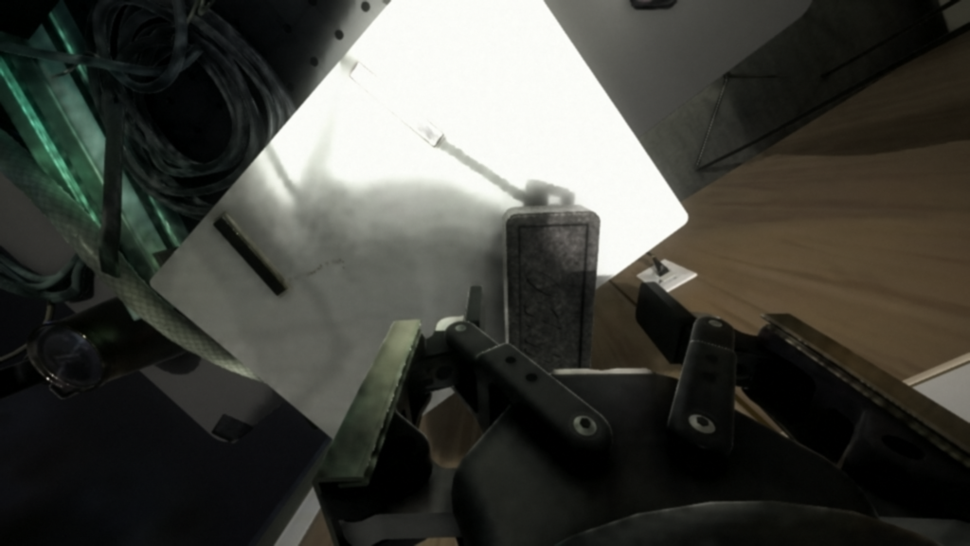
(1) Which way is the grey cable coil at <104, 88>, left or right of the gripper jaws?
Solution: left
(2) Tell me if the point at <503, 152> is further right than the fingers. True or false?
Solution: false
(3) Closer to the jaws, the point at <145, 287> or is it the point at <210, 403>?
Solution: the point at <145, 287>
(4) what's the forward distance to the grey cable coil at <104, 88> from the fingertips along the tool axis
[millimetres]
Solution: 79 millimeters
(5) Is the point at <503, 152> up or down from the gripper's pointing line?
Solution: up
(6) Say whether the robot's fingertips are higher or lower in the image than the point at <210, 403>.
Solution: higher
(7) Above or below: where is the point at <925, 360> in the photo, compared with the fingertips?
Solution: below
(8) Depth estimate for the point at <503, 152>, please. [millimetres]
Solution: 186 millimeters
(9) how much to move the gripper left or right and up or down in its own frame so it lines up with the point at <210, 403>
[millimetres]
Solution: 311 millimeters to the left, then 166 millimeters down
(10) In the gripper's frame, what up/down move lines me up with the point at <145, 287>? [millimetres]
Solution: 21 millimeters down
